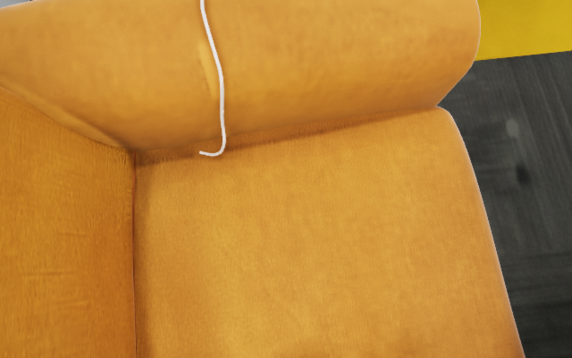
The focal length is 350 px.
Find the distance between the spot at column 79, row 185 and the camera.
Options: 0.68 metres | 0.42 metres
0.42 metres

what depth is the spot at column 433, row 123 at
Options: 0.28 metres | 0.57 metres
0.57 metres

What distance is the spot at column 130, row 190 from the camera at?
Options: 0.51 metres | 0.33 metres | 0.21 metres | 0.79 metres
0.51 metres

Please report the distance between the lens and the spot at column 535, row 351.
Options: 0.60 metres | 0.89 metres | 0.41 metres | 0.27 metres
0.89 metres

Of the two, the spot at column 514, row 124 and the spot at column 464, row 198, which one is farther back?
Options: the spot at column 464, row 198 | the spot at column 514, row 124
the spot at column 514, row 124

From the camera, how far is the spot at column 264, row 316?
Options: 0.73 metres | 0.31 metres | 0.47 metres
0.47 metres

